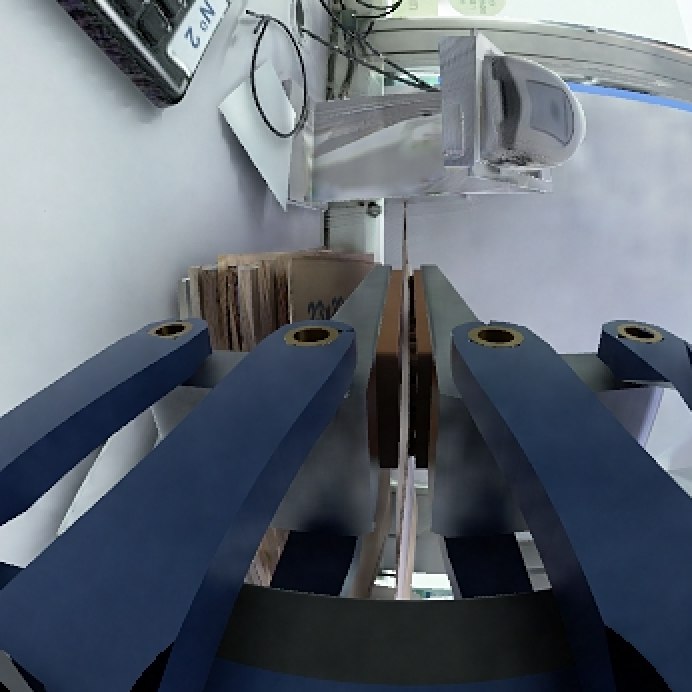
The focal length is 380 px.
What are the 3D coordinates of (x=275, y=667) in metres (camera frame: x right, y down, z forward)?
(-0.004, 0.016, 0.014)

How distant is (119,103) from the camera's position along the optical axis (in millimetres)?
122

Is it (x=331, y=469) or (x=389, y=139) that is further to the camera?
(x=389, y=139)

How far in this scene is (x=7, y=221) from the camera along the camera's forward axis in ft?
0.288

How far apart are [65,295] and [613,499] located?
16.1 cm

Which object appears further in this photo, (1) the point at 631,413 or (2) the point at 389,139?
(2) the point at 389,139

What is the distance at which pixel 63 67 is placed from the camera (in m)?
0.088

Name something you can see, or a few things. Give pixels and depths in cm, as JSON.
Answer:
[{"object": "loose white slip", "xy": [271, 169], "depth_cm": 24.2}, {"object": "barcode scanner", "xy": [549, 131], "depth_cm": 16.9}, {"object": "scanner stand", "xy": [331, 147], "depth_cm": 31.5}]

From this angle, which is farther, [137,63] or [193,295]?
[193,295]

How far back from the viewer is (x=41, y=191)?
0.323 feet

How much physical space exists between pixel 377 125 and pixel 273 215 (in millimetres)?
126

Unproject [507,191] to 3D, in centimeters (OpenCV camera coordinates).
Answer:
(13.2, -12.8, 27.7)

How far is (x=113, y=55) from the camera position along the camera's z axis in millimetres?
103

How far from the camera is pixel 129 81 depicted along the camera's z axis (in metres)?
0.122

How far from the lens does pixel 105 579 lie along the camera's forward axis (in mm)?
13

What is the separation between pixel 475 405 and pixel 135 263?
16.8cm

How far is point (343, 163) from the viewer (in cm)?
31.5
